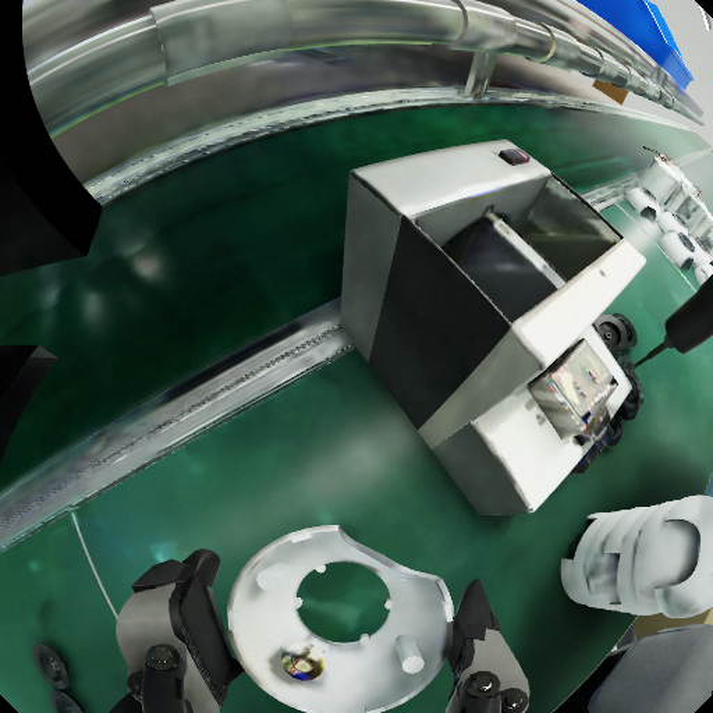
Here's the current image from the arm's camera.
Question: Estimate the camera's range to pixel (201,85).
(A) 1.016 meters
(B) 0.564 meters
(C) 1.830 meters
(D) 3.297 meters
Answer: B

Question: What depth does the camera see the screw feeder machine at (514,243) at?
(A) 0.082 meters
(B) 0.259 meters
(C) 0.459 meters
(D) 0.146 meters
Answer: D

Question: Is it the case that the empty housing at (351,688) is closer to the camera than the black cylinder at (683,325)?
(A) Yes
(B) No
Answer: A

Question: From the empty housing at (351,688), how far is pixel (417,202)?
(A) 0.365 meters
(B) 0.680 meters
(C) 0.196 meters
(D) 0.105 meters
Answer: C

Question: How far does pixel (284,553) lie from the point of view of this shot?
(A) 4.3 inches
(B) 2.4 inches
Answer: A

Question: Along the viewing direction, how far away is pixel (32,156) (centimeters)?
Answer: 0.8 centimeters

